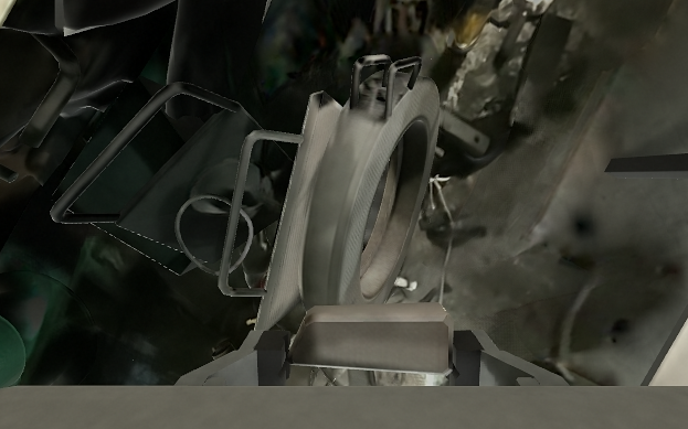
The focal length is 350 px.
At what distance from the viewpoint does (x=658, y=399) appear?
0.253 ft

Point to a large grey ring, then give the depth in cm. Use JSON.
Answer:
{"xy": [397, 136], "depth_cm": 54.3}

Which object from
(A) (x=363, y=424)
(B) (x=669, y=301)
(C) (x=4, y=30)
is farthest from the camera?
(B) (x=669, y=301)

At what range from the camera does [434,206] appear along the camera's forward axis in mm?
924

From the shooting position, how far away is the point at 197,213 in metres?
0.477

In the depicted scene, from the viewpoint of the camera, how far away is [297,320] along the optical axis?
983mm

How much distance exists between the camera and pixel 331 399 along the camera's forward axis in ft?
0.263

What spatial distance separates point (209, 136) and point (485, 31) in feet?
2.523

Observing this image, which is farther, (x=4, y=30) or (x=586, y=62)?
(x=586, y=62)

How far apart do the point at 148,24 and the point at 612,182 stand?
44.59 inches

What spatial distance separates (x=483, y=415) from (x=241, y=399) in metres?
0.053

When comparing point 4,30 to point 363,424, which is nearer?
point 363,424

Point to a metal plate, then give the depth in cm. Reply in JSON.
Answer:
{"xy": [284, 277], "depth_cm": 48.2}

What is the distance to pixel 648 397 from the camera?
7.8 cm

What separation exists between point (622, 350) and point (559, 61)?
801 millimetres

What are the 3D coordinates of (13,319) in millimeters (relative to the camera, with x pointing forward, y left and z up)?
(919, 823, -263)

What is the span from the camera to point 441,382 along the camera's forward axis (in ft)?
3.298

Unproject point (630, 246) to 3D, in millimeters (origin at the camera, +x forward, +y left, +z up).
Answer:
(915, -767, -86)

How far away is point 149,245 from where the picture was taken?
783 mm
